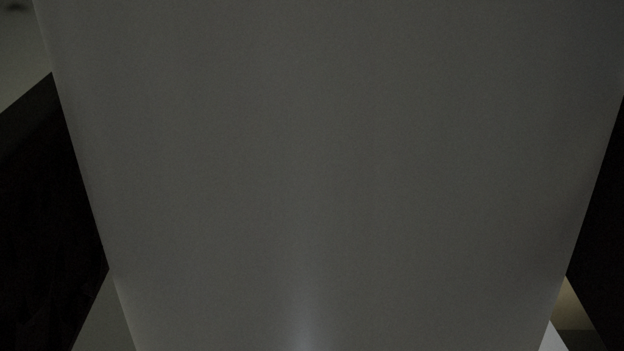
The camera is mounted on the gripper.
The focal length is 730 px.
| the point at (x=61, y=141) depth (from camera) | 2.6 inches |
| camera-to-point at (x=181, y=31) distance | 1.7 inches |
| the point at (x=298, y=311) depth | 2.3 inches |
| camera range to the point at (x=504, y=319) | 2.6 inches |
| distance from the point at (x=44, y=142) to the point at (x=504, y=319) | 1.7 inches |
